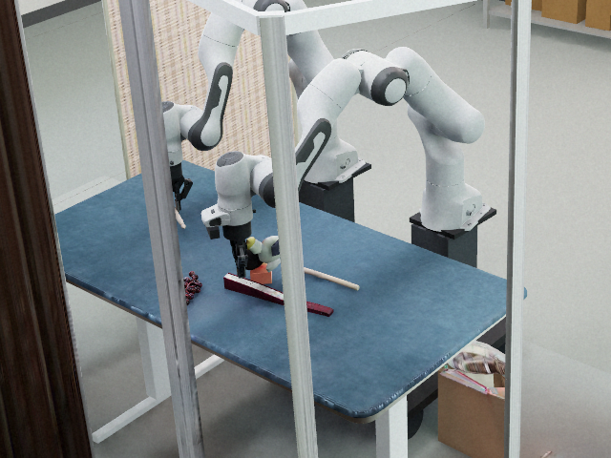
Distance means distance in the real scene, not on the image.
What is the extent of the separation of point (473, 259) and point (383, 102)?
72.0 centimetres

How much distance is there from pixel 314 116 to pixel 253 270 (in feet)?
1.65

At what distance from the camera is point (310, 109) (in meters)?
3.07

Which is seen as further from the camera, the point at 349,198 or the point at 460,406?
the point at 349,198

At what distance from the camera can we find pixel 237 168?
303.7 cm

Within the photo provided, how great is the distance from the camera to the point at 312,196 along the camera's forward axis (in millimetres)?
3860

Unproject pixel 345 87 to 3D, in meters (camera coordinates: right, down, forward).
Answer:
(0.101, -0.362, 3.087)

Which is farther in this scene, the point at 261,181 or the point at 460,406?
the point at 460,406

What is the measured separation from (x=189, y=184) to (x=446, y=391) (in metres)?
1.00

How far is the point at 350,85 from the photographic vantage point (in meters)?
3.09

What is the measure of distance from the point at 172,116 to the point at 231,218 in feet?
1.75

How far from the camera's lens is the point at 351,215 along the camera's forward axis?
155.77 inches

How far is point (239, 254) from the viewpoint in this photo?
3.16 m

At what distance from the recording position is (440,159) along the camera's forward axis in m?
3.43

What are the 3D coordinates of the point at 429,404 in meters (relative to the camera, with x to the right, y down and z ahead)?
(0.387, 0.548, 3.786)

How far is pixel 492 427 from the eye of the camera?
11.804 feet

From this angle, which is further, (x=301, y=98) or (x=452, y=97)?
(x=452, y=97)
